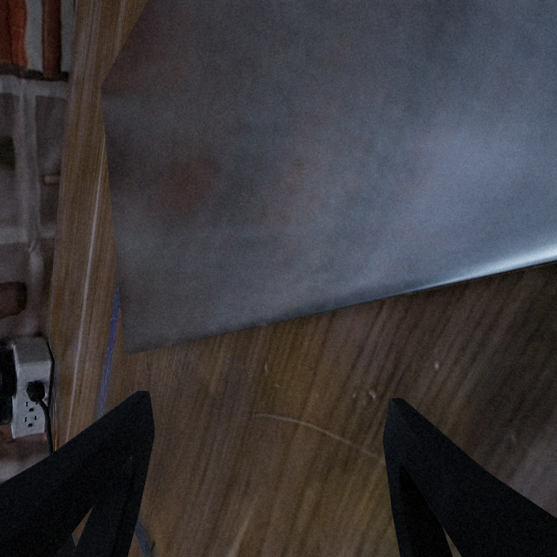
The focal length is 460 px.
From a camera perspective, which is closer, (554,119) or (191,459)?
(554,119)

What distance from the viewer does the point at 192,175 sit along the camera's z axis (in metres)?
0.262

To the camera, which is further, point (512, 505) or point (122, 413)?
point (122, 413)

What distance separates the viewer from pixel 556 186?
111mm

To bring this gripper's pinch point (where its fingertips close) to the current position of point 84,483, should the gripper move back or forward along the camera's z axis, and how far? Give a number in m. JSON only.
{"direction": "back", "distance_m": 0.036}

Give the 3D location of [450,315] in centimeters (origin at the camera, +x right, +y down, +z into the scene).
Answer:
(5.9, 1.3, 15.7)

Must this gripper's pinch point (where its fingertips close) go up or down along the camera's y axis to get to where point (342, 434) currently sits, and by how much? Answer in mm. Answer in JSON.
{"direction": "down", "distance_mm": 35}

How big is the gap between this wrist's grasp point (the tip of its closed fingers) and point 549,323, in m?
0.086

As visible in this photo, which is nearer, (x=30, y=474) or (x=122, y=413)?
(x=30, y=474)

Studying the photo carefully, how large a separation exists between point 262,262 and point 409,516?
0.441 ft

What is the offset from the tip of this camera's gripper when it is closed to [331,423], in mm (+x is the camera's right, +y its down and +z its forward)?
(26, 32, 95)

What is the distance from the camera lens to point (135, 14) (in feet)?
1.252

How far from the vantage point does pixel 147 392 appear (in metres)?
0.105

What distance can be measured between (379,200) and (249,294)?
3.44 inches

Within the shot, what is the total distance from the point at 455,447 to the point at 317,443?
5.52 inches

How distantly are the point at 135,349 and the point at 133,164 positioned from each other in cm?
13.9

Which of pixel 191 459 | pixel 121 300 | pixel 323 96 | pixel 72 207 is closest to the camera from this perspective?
pixel 323 96

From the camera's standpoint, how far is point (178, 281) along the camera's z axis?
0.281 metres

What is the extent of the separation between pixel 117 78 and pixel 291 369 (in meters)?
0.279

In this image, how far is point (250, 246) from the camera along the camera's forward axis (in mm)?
217

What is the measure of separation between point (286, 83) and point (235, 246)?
0.260ft

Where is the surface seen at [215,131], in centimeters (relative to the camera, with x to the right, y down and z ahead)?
(-3.4, -7.8, 24.1)

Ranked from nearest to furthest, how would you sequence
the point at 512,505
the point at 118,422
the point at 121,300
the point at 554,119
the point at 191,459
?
the point at 512,505 → the point at 118,422 → the point at 554,119 → the point at 191,459 → the point at 121,300

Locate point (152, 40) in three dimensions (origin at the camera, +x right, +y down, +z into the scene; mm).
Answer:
(-84, -159, 304)

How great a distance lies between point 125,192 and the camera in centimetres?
35.1

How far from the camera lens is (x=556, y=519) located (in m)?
0.062

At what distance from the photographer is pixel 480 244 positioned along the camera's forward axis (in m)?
0.127
